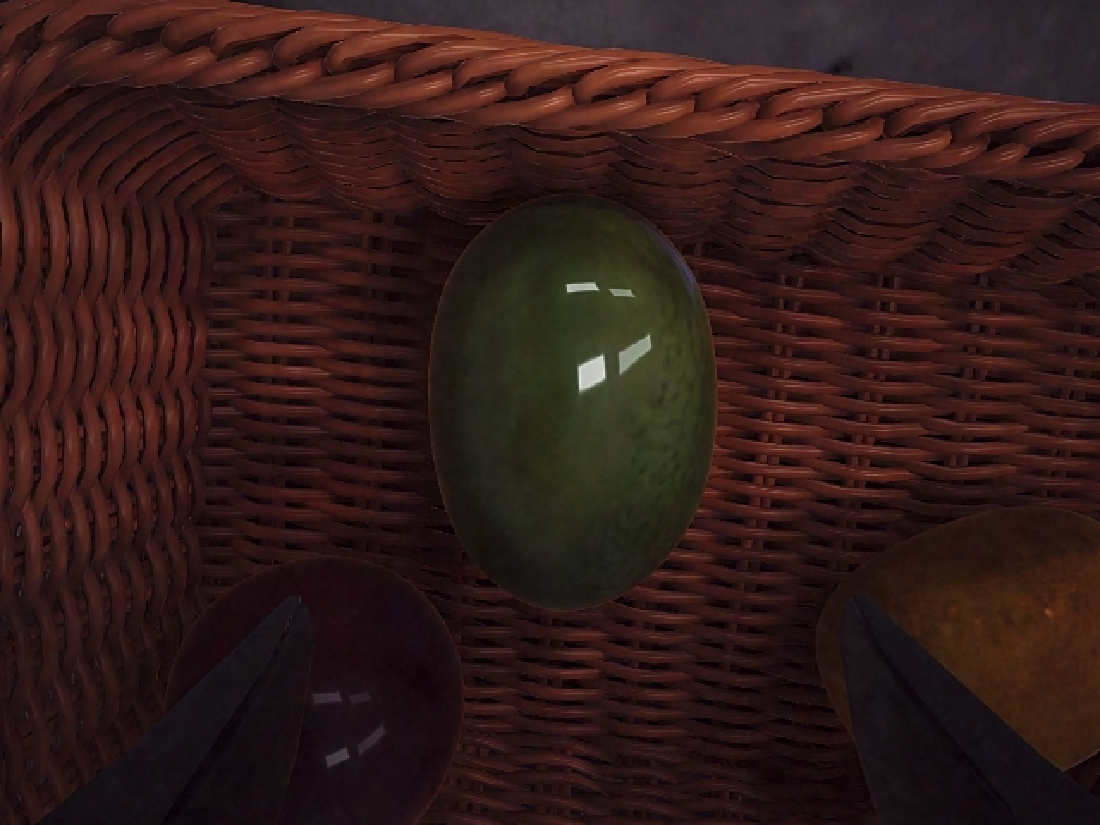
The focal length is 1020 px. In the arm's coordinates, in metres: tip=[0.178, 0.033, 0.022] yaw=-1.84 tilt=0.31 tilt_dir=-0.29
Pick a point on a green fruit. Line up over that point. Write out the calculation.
Green fruit: at (568, 356)
Spot straight below the gripper: (569, 545)
Gap right in the image ~ 0.000 m
Gap up in the image ~ 0.035 m
Image right, in the arm's axes = (cos(yaw), sin(yaw)) = (cos(-1.84), sin(-1.84)) = (-0.266, -0.964)
Image up, in the arm's axes = (-sin(yaw), cos(yaw)) = (0.964, -0.266)
Move = gap right * image right + gap up * image up = 0.000 * (-0.266, -0.964) + 0.035 * (0.964, -0.266) = (0.034, -0.009) m
New position = tip + move = (0.178, 0.033) + (0.034, -0.009) = (0.212, 0.024) m
Distance to move = sqrt(0.034**2 + (-0.009)**2) = 0.035 m
Lined up to begin with (within 0.02 m)? 0.035 >= 0.02, so no
